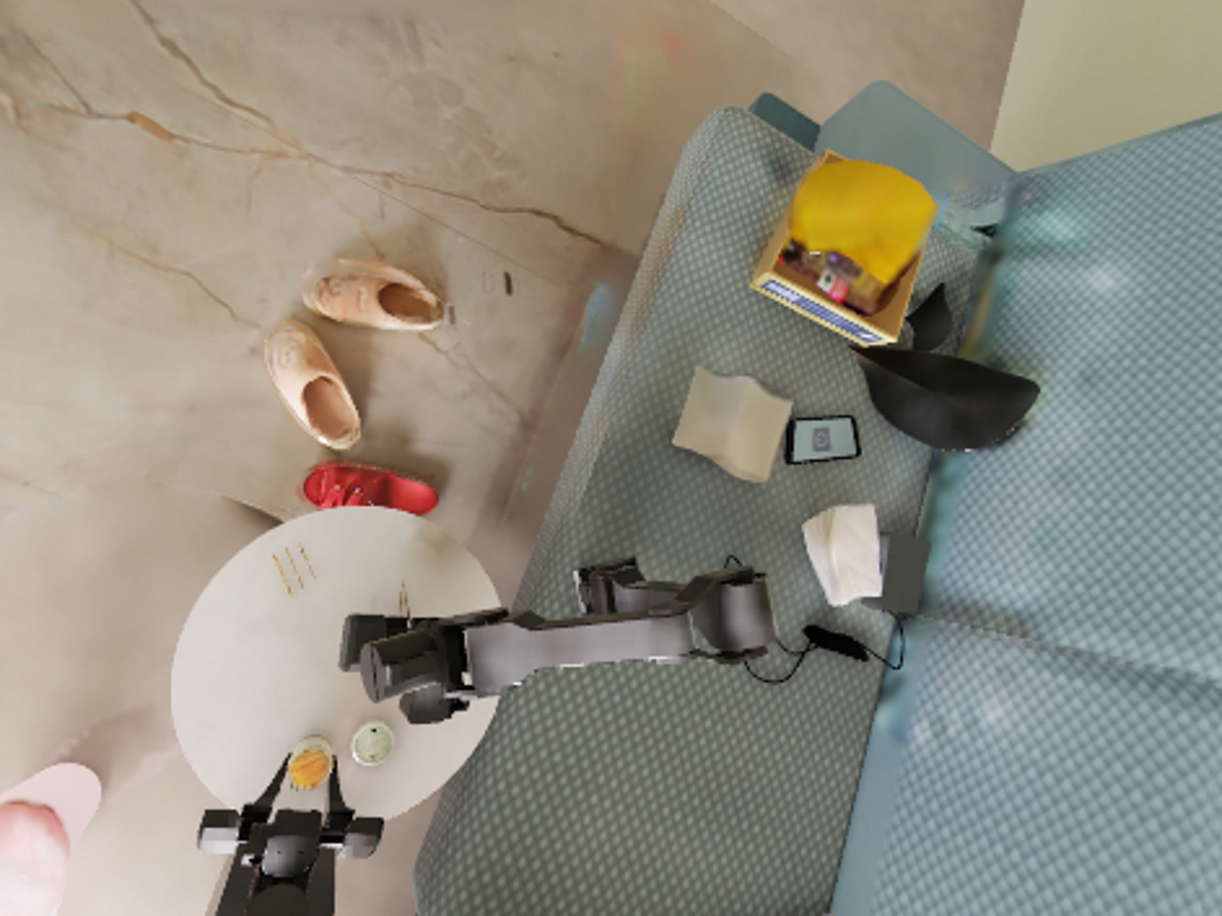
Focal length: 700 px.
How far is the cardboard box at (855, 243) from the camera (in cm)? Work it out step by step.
True span ≈ 32.1 cm
Edge pixels: (817, 321), (893, 169)
Apparent span = √((893 − 817)² + (321 − 169)²) = 170 px
Depth = focal length × true span ÷ apparent span = 700 × 32.1 ÷ 170 = 132.2 cm
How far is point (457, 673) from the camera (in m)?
0.70
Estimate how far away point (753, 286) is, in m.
1.21
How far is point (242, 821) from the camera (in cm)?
76.2
